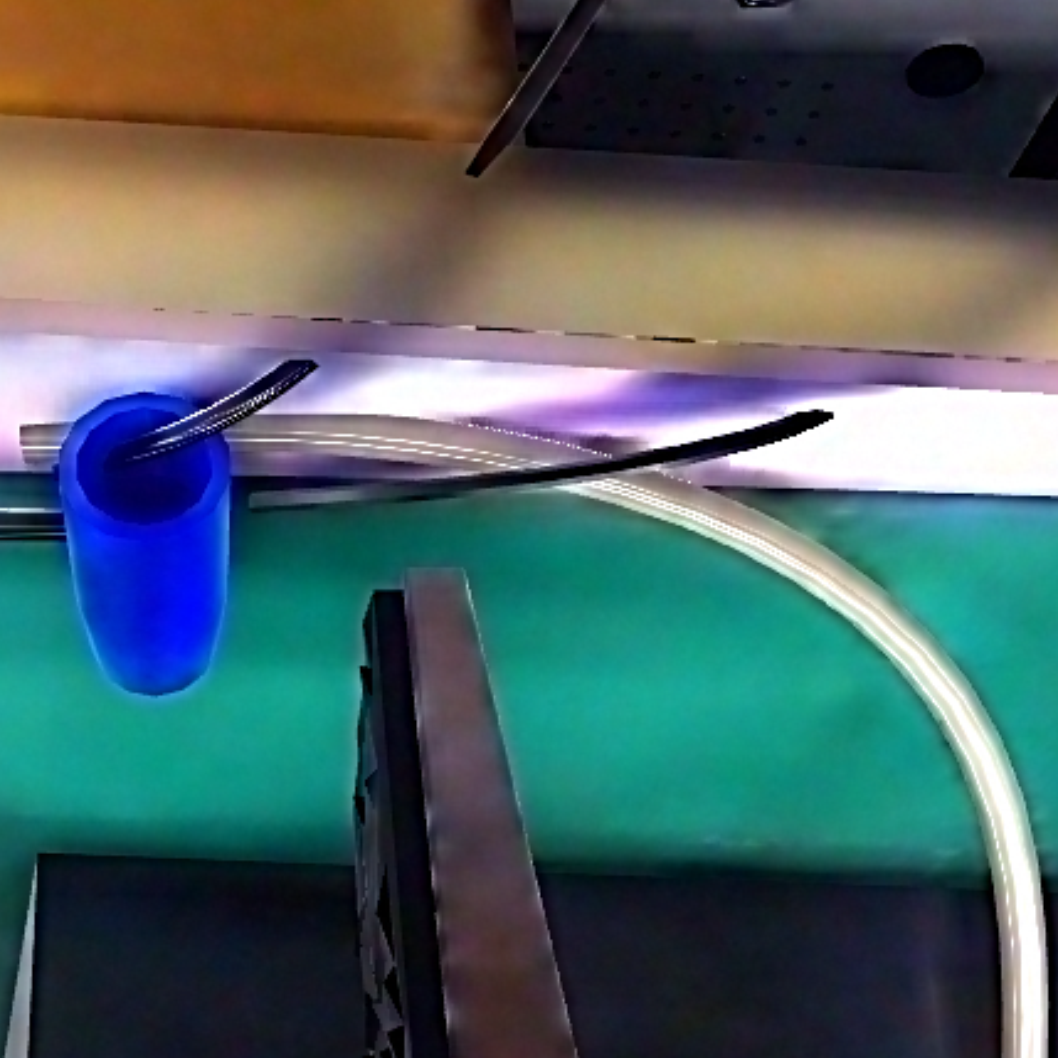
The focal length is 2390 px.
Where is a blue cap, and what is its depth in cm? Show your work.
Position in the image: (159, 561)
Opposite edges: (67, 543), (229, 543)
Apparent size = 229 - 67 = 162 px
Real size ≈ 1.1 cm
Depth = focal length × real size / apparent size = 2390 × 1.1 / 162 = 16.2 cm
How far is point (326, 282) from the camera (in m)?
0.154
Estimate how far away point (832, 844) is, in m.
0.225
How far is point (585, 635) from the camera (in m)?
0.187
